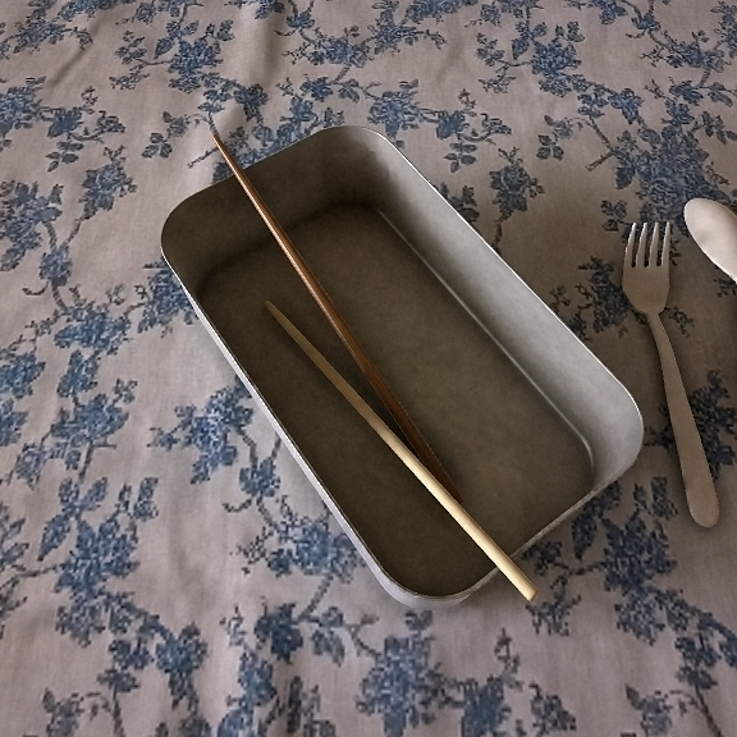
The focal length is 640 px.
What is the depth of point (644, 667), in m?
0.268
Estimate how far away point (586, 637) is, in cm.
27.3
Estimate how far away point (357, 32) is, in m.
0.434
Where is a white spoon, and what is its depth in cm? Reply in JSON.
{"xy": [710, 229], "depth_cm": 34.6}
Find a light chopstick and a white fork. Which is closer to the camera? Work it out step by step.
Light chopstick: at (529, 586), depth ≈ 21.7 cm
White fork: at (648, 285), depth ≈ 34.5 cm
Compare the depths: 21.7 < 34.5
Closer to the camera: light chopstick
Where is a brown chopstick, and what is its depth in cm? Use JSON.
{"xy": [411, 434], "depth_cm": 29.1}
